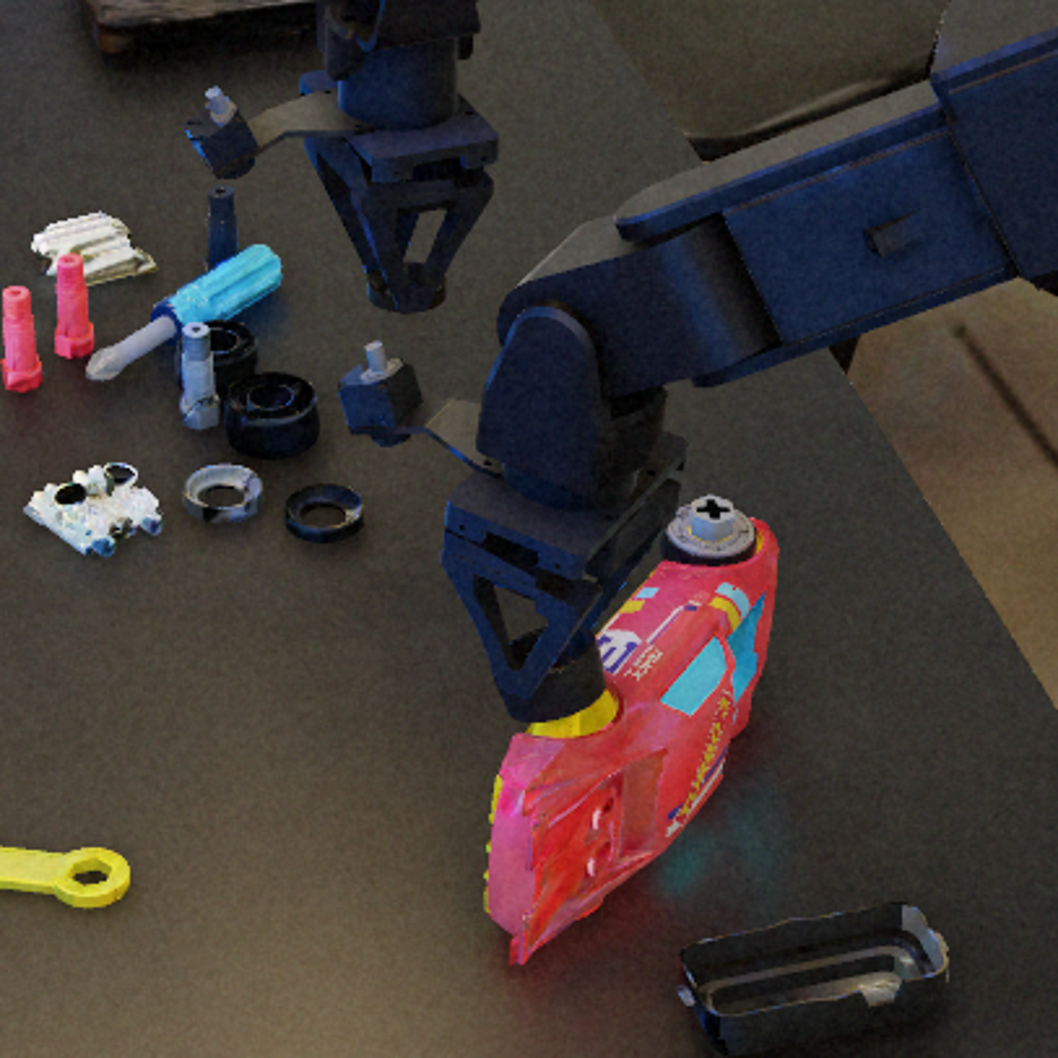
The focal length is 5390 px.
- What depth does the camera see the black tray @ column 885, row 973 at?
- about 232 cm
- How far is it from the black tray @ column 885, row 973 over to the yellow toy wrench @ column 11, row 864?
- about 39 cm
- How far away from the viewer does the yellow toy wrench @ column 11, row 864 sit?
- about 238 cm
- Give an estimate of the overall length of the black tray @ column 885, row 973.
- about 12 cm
